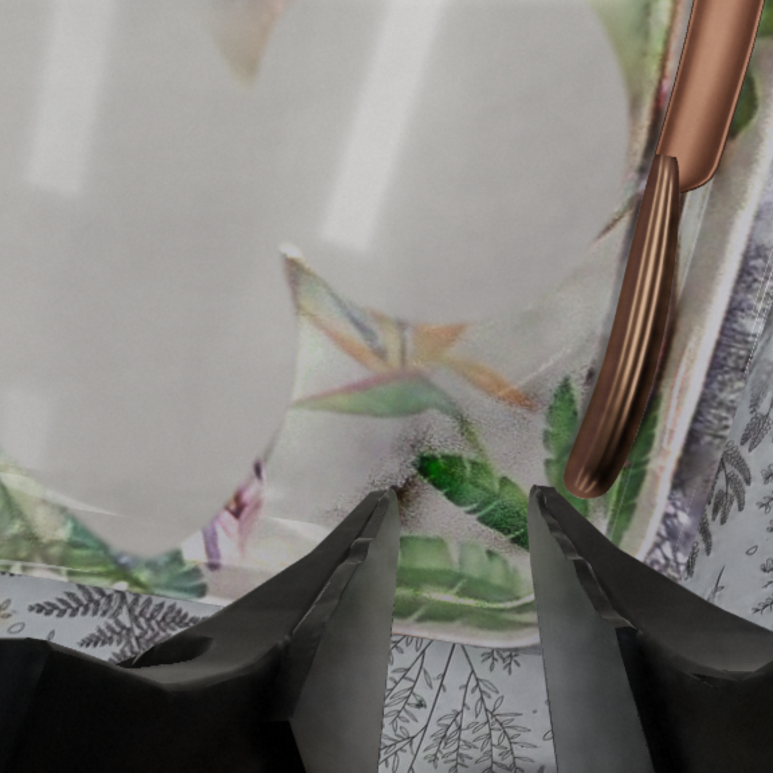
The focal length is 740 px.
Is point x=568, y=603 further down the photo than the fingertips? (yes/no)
yes
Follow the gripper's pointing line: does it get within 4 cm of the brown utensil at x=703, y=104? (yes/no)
no
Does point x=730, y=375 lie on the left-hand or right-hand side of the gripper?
right
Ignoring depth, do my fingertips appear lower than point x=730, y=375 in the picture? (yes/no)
yes
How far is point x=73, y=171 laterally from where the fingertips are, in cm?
10.4 cm left
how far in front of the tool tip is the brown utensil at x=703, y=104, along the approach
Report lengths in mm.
around 99 mm
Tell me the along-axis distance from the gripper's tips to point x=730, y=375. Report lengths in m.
around 0.054 m
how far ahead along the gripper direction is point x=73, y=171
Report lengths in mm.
around 98 mm
